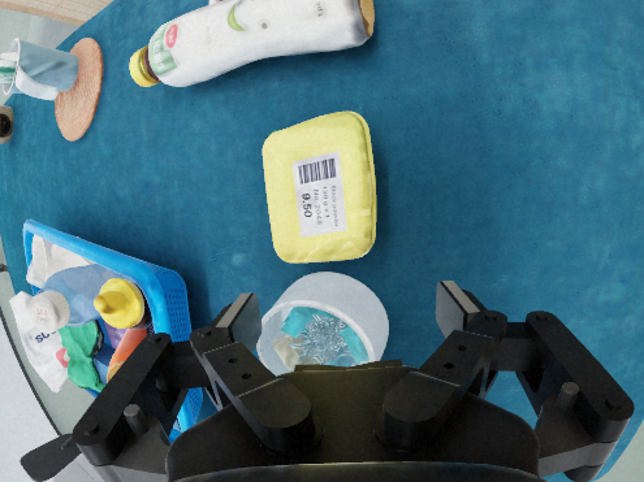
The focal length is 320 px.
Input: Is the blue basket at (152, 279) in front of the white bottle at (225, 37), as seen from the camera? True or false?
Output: False
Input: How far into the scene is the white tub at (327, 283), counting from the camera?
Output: Around 25.4 cm
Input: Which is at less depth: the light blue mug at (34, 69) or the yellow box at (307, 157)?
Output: The yellow box
